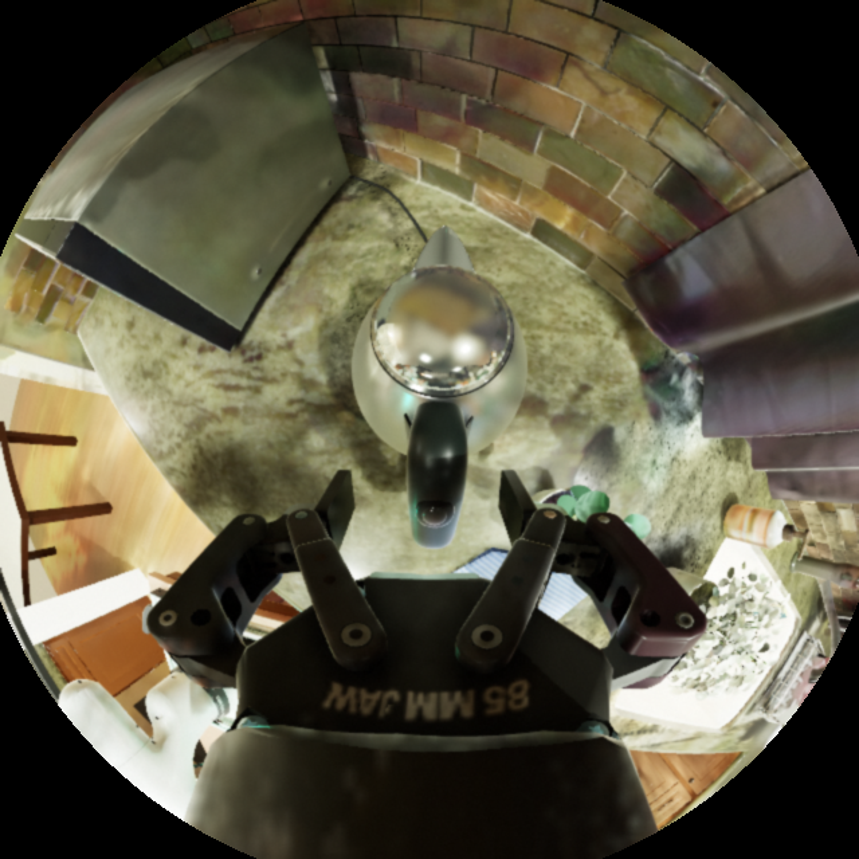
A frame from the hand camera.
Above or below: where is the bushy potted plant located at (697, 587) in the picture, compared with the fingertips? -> Below.
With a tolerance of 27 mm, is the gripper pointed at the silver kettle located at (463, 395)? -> No.
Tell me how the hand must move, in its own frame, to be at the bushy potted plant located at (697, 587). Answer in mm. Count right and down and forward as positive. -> +352, +210, +59
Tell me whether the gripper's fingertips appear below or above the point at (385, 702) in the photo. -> Above.
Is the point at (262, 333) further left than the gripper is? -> Yes.
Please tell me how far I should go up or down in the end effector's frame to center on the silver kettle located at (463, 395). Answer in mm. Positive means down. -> -37
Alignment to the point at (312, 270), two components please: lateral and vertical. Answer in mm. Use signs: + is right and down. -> -170, -166
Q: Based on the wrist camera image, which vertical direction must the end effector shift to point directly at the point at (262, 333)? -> up
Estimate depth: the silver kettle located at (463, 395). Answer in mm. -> 169
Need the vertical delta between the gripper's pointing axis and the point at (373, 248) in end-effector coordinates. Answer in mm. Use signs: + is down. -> -193
